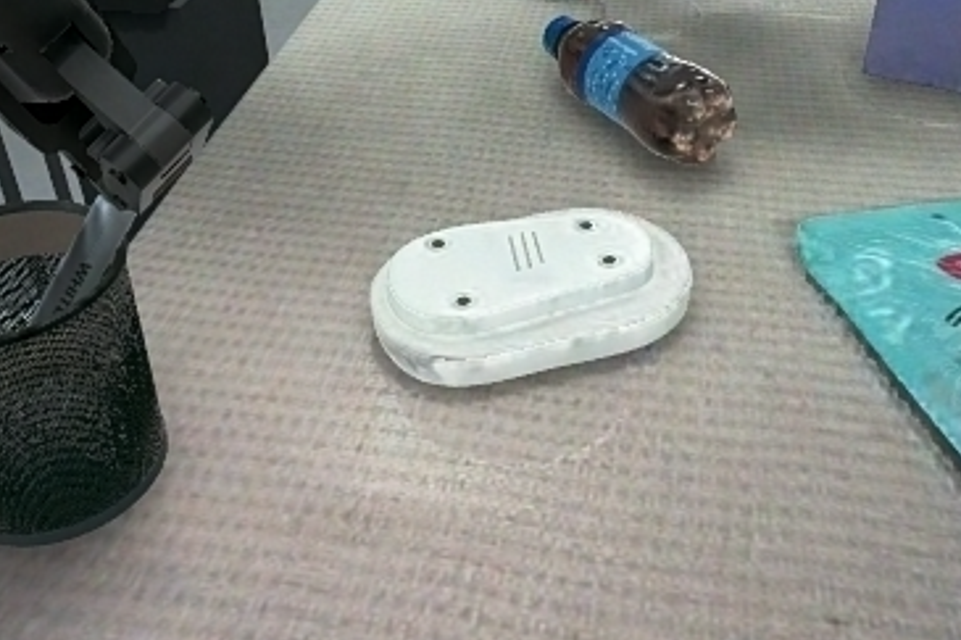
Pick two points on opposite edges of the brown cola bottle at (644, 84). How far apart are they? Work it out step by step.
Physical size ≈ 4.9 cm
Edges: (619, 123), (666, 53)
Size in the image = √((666 - 619)² + (123 - 53)²) = 84 px
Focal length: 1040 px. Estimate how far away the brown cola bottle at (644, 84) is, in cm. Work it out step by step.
Distance = focal length × physical size / size in the image = 1040 × 4.9 / 84 = 60.7 cm
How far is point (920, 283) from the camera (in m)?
0.484
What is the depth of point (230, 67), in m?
0.930
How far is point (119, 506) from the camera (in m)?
0.401
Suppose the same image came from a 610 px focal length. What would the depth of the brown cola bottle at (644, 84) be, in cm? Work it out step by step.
Distance = focal length × physical size / size in the image = 610 × 4.9 / 84 = 35.6 cm
